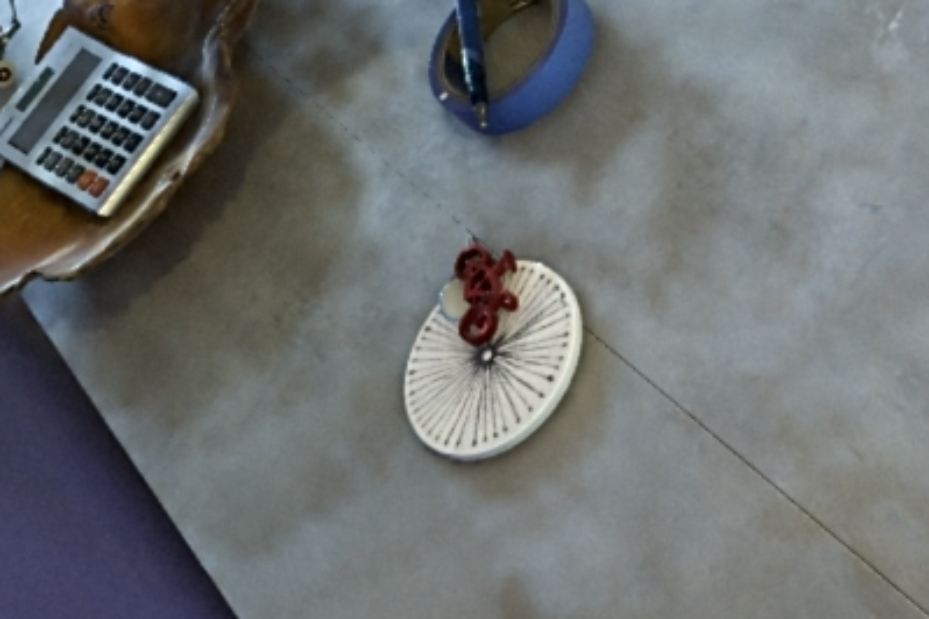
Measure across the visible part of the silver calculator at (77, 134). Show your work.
Actual span ≈ 10.2 cm
Opposite edges: (41, 182), (136, 58)
Apparent span = sqrt((136 - 41)^2 + (182 - 58)^2) = 156 px
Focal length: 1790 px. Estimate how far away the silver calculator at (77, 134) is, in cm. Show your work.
Depth = focal length * actual span / apparent span = 1790 * 10.2 / 156 = 117.0 cm
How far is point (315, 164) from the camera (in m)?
1.057
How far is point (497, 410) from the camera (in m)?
0.849
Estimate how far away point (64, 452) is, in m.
1.009
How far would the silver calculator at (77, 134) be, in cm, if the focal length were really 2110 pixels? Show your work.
Depth = focal length * actual span / apparent span = 2110 * 10.2 / 156 = 138.0 cm
